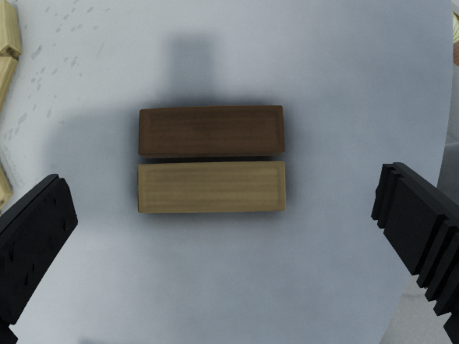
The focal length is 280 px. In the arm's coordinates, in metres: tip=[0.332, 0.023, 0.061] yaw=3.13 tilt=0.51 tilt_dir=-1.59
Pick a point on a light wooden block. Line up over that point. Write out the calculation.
Light wooden block: at (229, 193)
Going straight down, the gripper lands at: (226, 195)
Gap right in the picture: about 0.001 m
Gap up in the picture: about 0.000 m
Picture right, in the arm's axes = (cos(yaw), sin(yaw)) = (cos(3.13), sin(3.13)) = (-1.000, 0.012)
Picture up, in the arm's axes = (-sin(yaw), cos(yaw)) = (-0.012, -1.000)
Move = gap right * picture right + gap up * picture up = 0.001 * (-1.000, 0.012) + 0.000 * (-0.012, -1.000) = (-0.001, 0.000) m
Target = tip + move = (0.332, 0.023) + (-0.001, 0.000) = (0.331, 0.023) m
Length of the move = sqrt((-0.001)^2 + 0.000^2) = 0.001 m
Lined up before the move (within 0.02 m)? 0.001 < 0.02, so yes
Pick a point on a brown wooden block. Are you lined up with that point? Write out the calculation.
Brown wooden block: at (183, 129)
Going straight down, the gripper lands at: (226, 195)
Gap right in the picture: about -0.019 m
Gap up in the picture: about 0.030 m
Picture right, in the arm's axes = (cos(yaw), sin(yaw)) = (cos(3.13), sin(3.13)) = (-1.000, 0.012)
Picture up, in the arm's axes = (-sin(yaw), cos(yaw)) = (-0.012, -1.000)
Move = gap right * picture right + gap up * picture up = -0.019 * (-1.000, 0.012) + 0.030 * (-0.012, -1.000) = (0.019, -0.030) m
Target = tip + move = (0.332, 0.023) + (0.019, -0.030) = (0.351, -0.007) m
Length of the move = sqrt(0.019^2 + (-0.030)^2) = 0.036 m
Lined up (within 0.02 m)? 0.036 >= 0.02, so no
